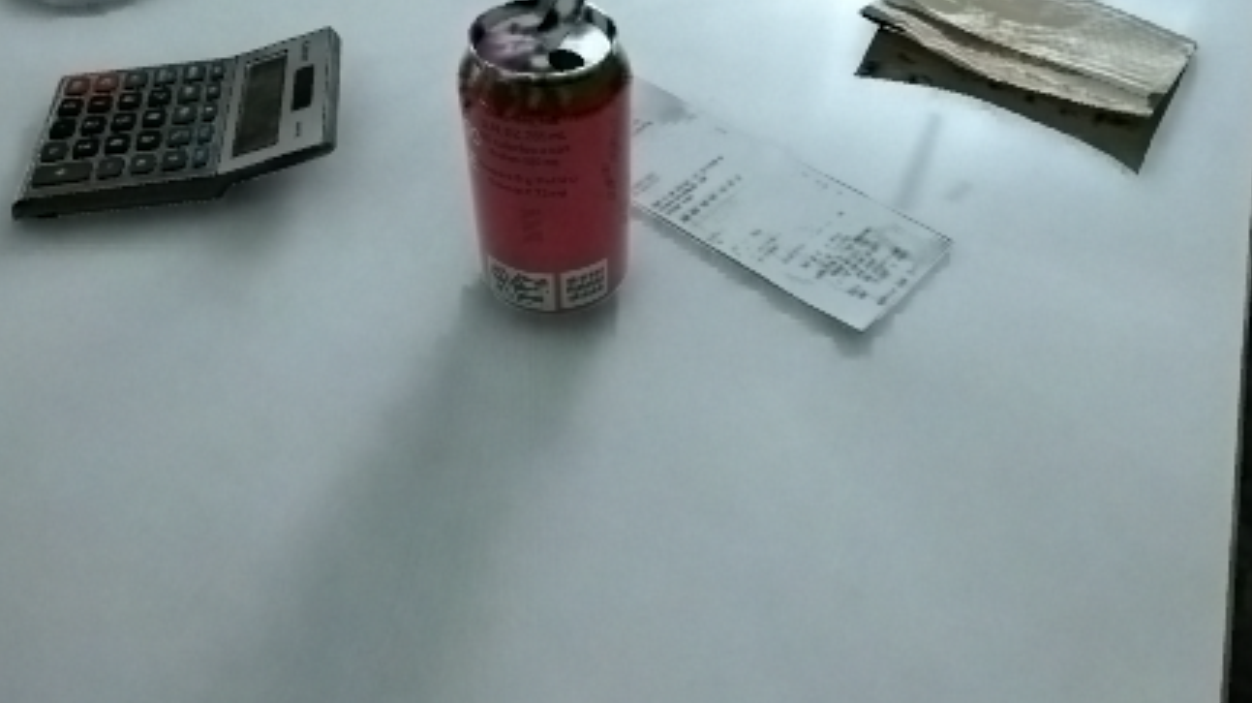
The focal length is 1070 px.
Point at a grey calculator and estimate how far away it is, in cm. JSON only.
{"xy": [251, 94], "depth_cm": 53.4}
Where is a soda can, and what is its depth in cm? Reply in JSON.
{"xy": [579, 120], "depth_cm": 38.2}
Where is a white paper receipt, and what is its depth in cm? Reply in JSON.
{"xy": [840, 245], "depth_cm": 49.0}
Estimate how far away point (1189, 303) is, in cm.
47.3
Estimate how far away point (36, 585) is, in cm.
35.7
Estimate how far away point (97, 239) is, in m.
0.480
